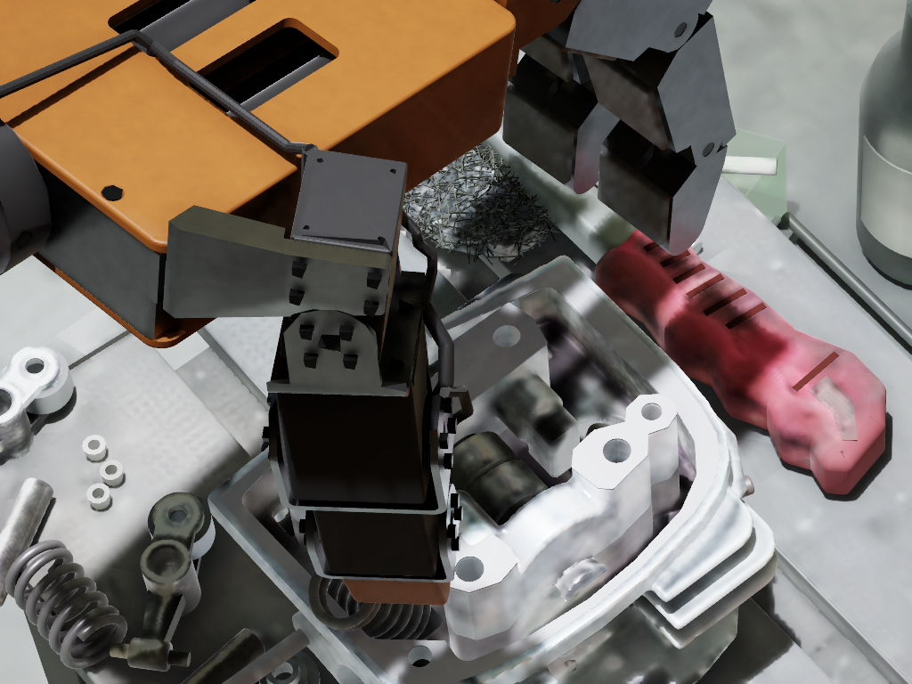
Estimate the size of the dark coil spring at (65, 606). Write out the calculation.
True size ≈ 4.1 cm
Endpoints: (22, 553), (106, 656)
Apparent size = sqrt((106 - 22)^2 + (656 - 553)^2) = 133 px
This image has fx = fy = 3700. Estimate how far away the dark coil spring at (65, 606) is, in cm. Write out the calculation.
Distance from the camera = focal length * true size / apparent size = 3700 * 4.1 / 133 = 114.1 cm
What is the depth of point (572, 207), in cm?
119.5
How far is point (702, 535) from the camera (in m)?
1.076
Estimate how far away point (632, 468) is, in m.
1.050
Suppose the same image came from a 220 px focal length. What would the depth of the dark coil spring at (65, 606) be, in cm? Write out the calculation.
Distance from the camera = focal length * true size / apparent size = 220 * 4.1 / 133 = 6.8 cm
